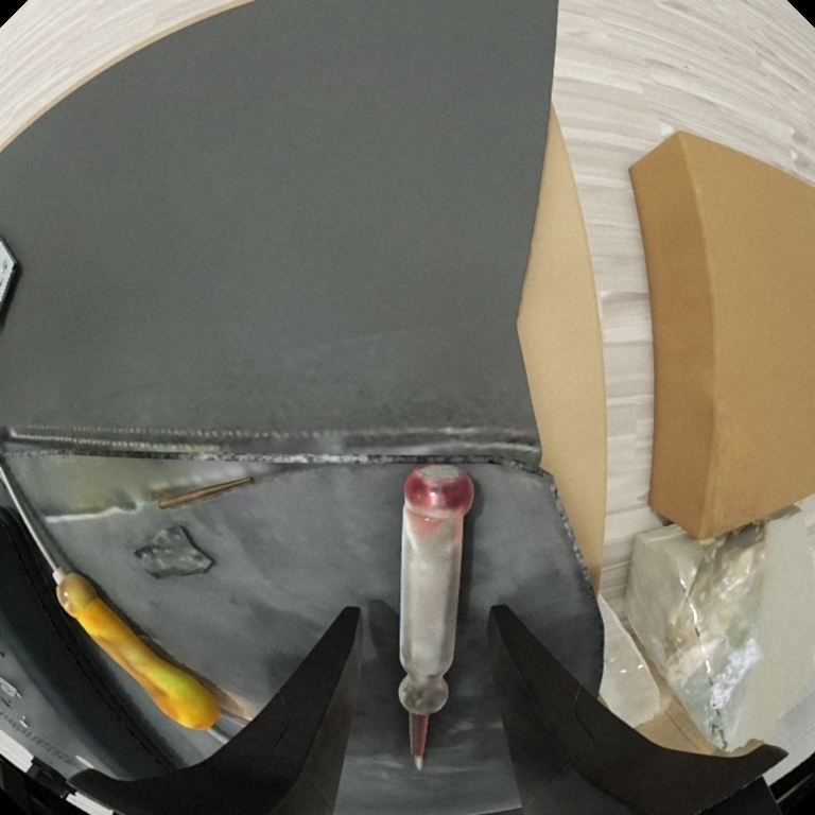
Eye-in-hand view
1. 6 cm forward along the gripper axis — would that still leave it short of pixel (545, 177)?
no
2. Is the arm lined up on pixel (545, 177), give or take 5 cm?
no
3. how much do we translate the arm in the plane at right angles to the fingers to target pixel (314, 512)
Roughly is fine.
3 cm to the left and 3 cm up
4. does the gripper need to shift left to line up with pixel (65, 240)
yes
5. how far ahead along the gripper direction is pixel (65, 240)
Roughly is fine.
3 cm
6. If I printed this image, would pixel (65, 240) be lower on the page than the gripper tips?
no
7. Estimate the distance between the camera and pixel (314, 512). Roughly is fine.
10 cm
